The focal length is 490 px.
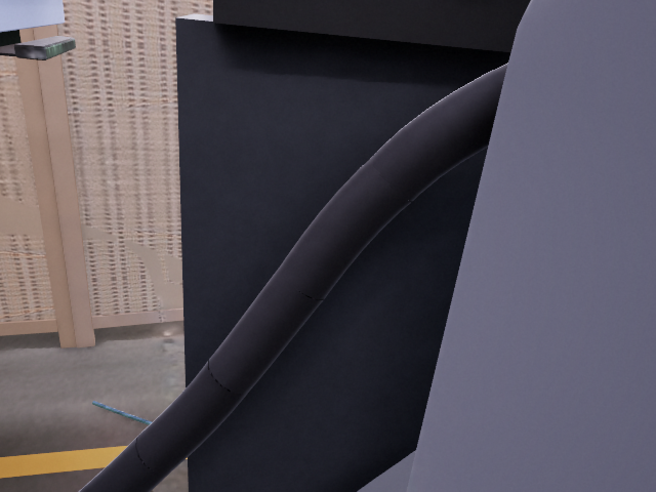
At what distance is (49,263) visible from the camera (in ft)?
3.437

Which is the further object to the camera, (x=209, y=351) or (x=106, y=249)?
(x=106, y=249)

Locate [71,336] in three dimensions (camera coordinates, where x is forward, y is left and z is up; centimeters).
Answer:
(113.2, 59.6, -21.0)

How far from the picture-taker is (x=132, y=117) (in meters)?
0.979

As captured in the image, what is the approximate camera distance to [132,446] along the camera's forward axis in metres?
0.143

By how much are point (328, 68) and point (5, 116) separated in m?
0.993

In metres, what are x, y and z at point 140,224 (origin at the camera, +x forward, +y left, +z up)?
(1.075, 0.412, 0.046)

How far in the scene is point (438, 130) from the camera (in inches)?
4.22

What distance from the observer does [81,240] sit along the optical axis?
1043mm

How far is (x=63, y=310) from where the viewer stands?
3.607 ft

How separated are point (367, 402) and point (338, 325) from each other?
42 millimetres

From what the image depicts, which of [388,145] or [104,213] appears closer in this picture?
[388,145]

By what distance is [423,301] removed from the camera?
7.34 inches

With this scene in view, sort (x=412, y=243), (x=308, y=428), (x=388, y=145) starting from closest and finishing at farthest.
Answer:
(x=388, y=145) < (x=412, y=243) < (x=308, y=428)

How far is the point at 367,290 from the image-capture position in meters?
0.179

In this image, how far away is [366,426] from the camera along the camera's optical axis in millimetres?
209

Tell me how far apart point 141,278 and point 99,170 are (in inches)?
10.43

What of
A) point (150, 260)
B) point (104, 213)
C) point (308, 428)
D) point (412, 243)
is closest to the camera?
point (412, 243)

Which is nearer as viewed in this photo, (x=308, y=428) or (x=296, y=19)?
(x=296, y=19)

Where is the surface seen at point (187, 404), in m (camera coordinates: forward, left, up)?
(0.137, 0.039, -0.044)

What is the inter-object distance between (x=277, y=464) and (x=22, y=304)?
1.079 meters

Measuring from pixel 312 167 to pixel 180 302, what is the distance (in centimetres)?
110.3

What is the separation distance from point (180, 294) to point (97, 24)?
59.9 cm
